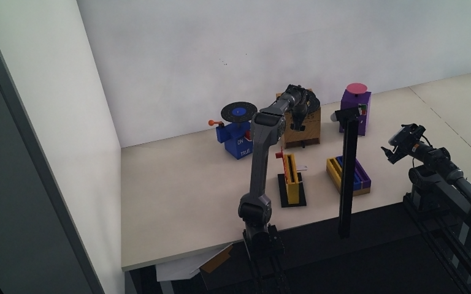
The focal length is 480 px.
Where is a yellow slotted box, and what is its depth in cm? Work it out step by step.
Pixel: (294, 194)
Edges: (290, 154), (296, 206)
Size in the image = sqrt((296 - 290)^2 + (206 - 154)^2) = 52 px
Real size: about 20.3 cm
Depth = focal length * real size / size in the image = 480 * 20.3 / 52 = 187.4 cm
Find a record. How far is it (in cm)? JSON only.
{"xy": [230, 113], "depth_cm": 194.0}
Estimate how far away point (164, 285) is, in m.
1.756
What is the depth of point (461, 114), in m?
2.112
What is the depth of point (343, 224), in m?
1.570
